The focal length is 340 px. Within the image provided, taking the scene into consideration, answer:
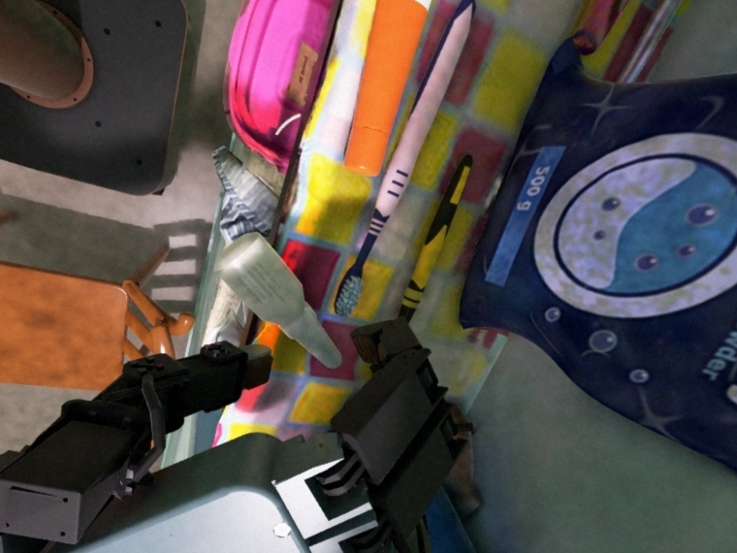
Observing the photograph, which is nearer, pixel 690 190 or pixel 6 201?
pixel 690 190

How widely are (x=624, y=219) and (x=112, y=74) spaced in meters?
0.993

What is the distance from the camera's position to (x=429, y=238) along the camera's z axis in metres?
0.235

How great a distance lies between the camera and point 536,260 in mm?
216

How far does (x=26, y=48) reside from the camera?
1.641 feet

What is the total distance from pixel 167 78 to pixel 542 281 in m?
0.934

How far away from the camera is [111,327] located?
0.775 meters

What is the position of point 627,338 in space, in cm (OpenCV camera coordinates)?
(12.9, 3.4, 19.3)

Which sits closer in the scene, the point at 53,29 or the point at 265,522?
the point at 265,522

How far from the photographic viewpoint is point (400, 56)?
18.7 cm

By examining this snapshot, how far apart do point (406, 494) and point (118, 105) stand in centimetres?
99.9

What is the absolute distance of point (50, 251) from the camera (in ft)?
3.185

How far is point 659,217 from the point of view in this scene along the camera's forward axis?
18.2 cm

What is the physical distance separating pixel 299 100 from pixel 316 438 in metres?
0.360

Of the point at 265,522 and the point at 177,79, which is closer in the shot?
the point at 265,522

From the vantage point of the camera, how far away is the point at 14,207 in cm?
90.7

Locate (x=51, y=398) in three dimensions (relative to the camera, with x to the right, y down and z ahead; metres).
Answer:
(-1.218, 0.467, 1.072)
